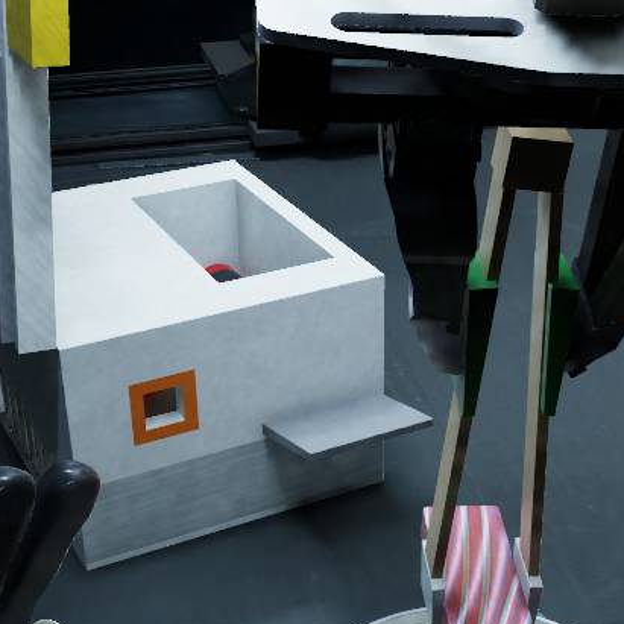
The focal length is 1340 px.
The z-distance from the camera to the spot at pixel (245, 413) is 60 centimeters.
The z-distance from the camera to the copier seen at (189, 287) is 59 centimeters.
The z-distance from the camera to the spot at pixel (148, 52) is 128 centimeters.
The z-distance from the camera to the spot at pixel (304, 330) is 59 centimeters.
The z-distance from the camera to the spot at pixel (158, 570) is 59 centimeters.
The z-distance from the camera to the spot at pixel (545, 72) is 27 centimeters.
